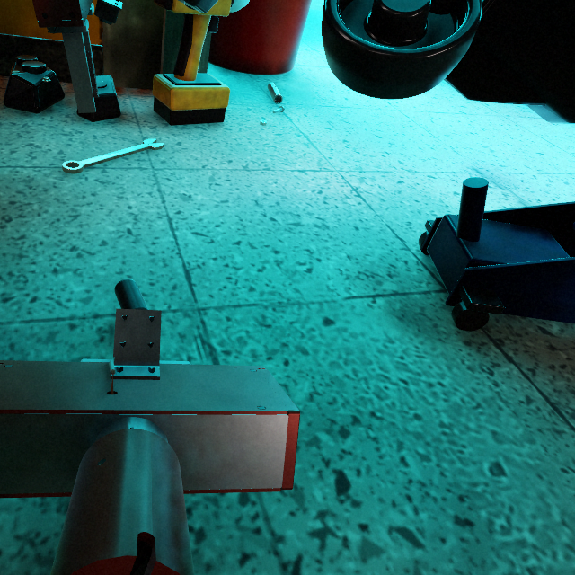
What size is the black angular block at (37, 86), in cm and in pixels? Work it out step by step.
Real size ~ 9.0 cm
Endpoints: (9, 79), (64, 93)
Apparent size = sqrt((64 - 9)**2 + (93 - 79)**2) = 57 px
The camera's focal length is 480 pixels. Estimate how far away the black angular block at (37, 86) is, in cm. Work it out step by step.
Distance = focal length * real size / apparent size = 480 * 9.0 / 57 = 75.8 cm
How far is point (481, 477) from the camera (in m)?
0.378
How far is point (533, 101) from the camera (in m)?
0.272
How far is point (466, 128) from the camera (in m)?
1.064
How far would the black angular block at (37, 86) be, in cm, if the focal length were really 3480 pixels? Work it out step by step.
Distance = focal length * real size / apparent size = 3480 * 9.0 / 57 = 549.5 cm
